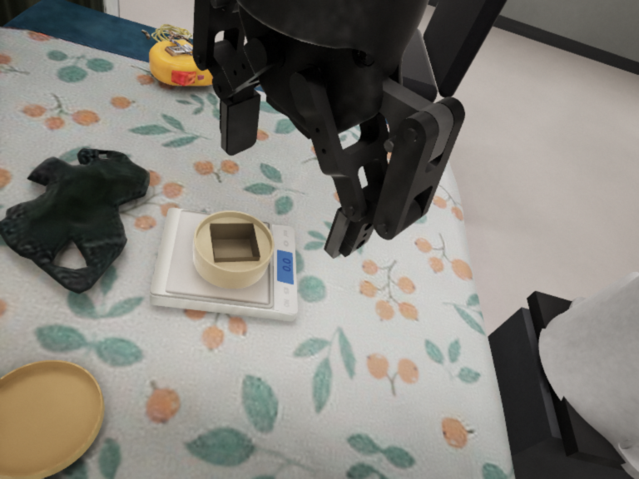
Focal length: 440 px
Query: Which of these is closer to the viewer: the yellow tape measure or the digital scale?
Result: The digital scale is in front.
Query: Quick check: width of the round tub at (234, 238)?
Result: About 2.6 inches.
